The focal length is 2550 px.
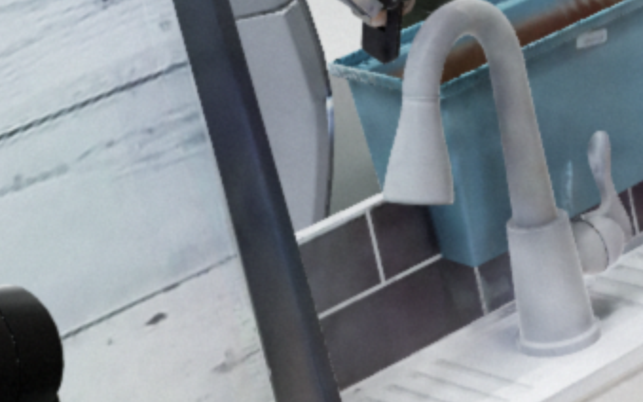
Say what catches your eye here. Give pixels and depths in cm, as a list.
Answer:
- grey faucet spout (530, 198): 143.5 cm

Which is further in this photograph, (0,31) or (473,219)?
(473,219)

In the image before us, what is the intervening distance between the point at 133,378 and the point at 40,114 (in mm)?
154

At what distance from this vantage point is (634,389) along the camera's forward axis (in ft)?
4.76

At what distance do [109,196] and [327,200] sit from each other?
1.698 feet

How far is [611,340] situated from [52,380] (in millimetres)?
921

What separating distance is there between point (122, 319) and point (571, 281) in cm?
27.1

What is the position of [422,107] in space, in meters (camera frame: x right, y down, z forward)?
(0.053, -0.050, 1.353)

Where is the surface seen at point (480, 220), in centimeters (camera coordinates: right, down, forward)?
(9.2, 1.1, 147.2)

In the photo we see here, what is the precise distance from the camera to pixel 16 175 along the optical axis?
128.6cm

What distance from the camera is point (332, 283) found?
4.771ft

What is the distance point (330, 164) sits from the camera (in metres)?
1.83

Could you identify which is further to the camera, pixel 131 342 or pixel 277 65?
pixel 277 65

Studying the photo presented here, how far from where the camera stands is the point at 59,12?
128.7 cm

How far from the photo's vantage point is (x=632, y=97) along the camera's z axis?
5.012 ft

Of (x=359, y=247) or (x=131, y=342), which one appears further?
(x=359, y=247)

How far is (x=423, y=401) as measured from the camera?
144.2 cm

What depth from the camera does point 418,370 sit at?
1.48 meters
